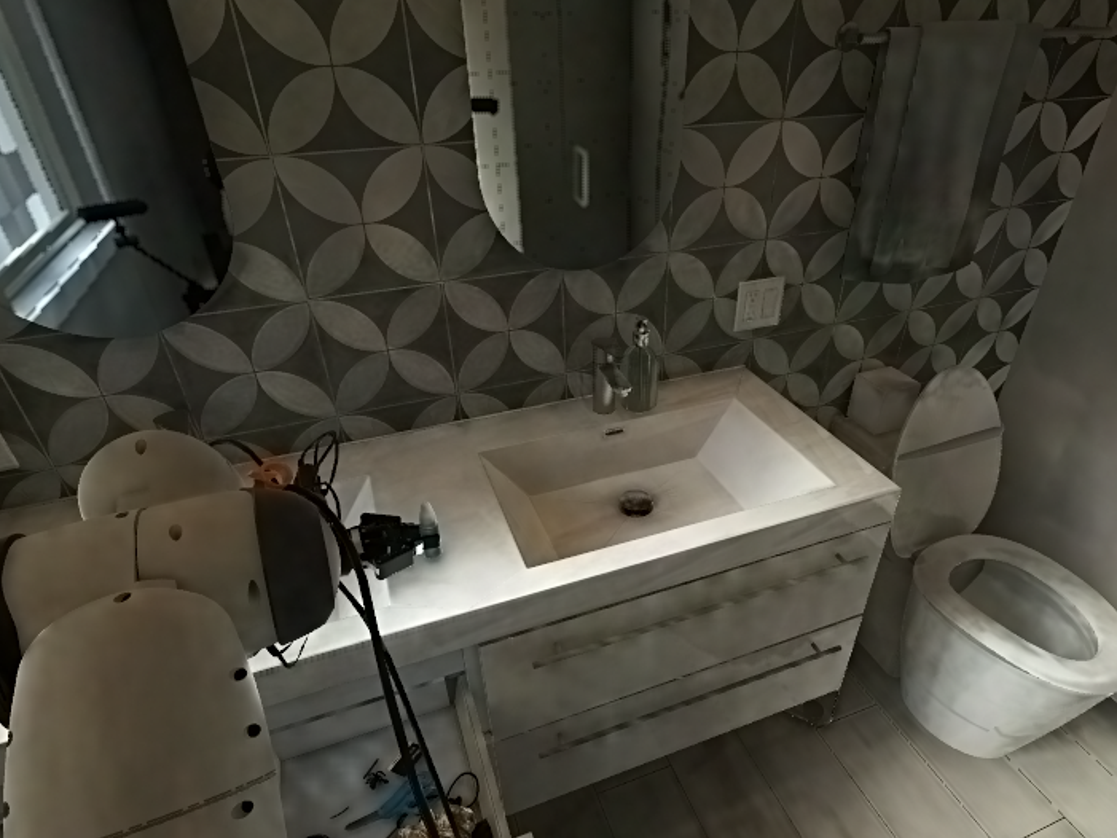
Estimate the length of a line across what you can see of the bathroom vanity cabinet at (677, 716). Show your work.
Actual size ~ 73.7 cm
Endpoints: (499, 778), (849, 657)
Apparent size = sqrt((849 - 499)**2 + (778 - 657)**2) = 370 px
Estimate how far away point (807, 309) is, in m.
1.487
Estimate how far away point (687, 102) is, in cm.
115.0
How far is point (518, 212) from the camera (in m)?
1.128
